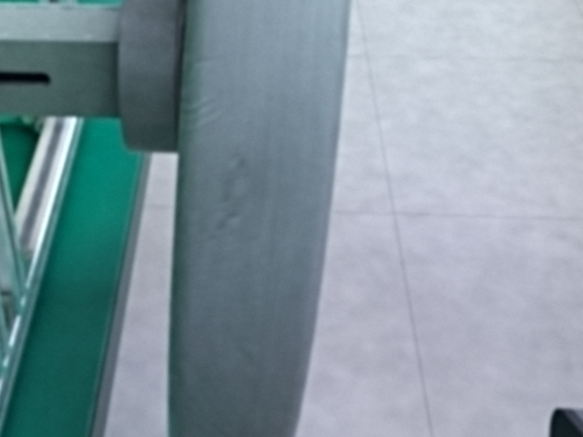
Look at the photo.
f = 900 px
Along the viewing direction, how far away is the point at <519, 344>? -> 1.571 m
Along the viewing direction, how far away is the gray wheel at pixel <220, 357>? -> 0.220 m
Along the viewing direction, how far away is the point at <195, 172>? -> 0.197 m
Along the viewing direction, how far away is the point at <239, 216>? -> 0.201 m
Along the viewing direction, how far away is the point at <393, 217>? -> 1.797 m
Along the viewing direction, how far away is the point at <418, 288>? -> 1.654 m
